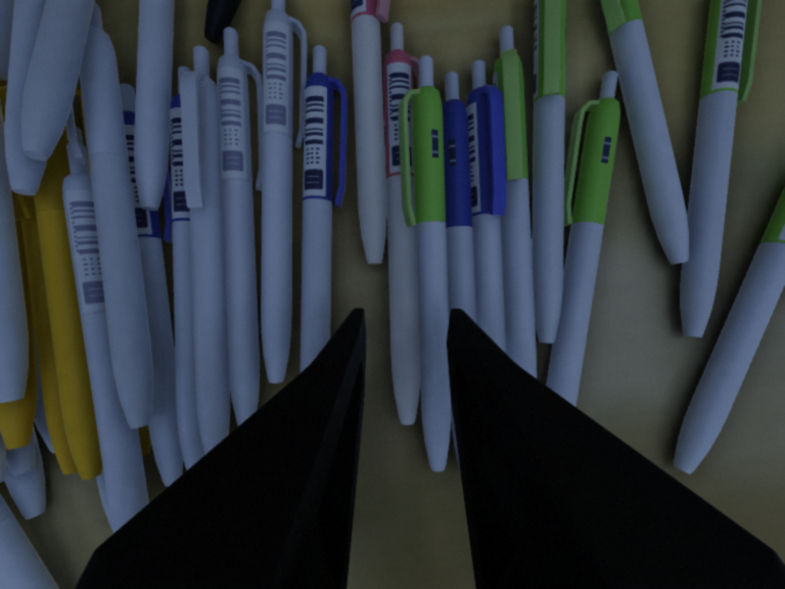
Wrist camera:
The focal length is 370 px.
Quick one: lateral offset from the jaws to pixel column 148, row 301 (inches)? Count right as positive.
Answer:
-3.5
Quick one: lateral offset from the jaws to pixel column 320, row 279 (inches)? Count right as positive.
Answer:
-1.2
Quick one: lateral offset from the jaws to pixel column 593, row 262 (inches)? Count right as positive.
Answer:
2.6
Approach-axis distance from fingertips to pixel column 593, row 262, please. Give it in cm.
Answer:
2.9
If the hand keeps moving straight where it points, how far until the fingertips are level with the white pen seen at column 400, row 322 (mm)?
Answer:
15
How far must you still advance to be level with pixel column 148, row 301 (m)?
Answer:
0.020
